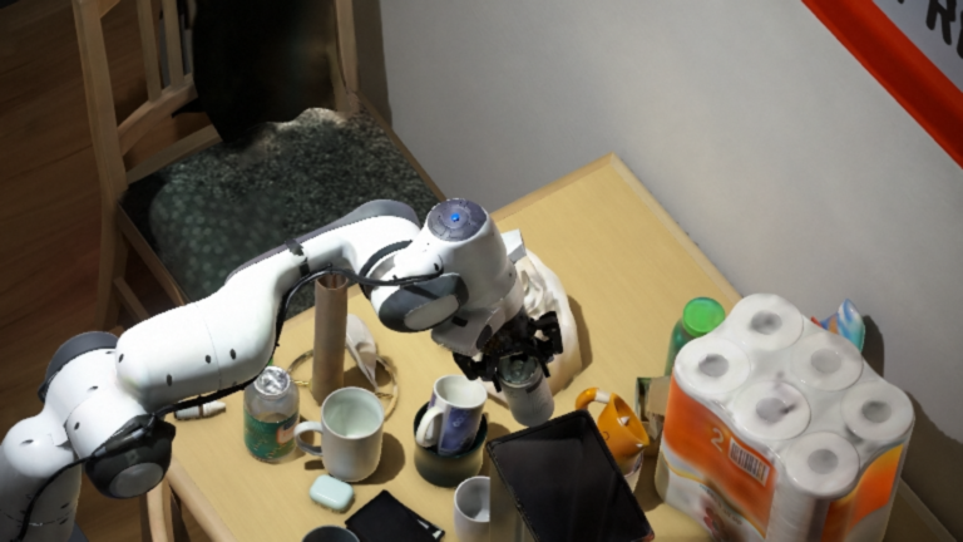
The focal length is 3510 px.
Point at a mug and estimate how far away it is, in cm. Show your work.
Location: (342, 459)
Opposite edges: (322, 460), (381, 402)
Size in the image = √((381 - 322)² + (460 - 402)²) = 83 px
Physical size ≈ 12.4 cm
Depth = focal length · physical size / size in the image = 3510 · 12.4 / 83 = 524.4 cm
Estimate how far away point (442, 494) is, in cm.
500.8
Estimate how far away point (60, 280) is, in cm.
615.6
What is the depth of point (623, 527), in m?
4.66
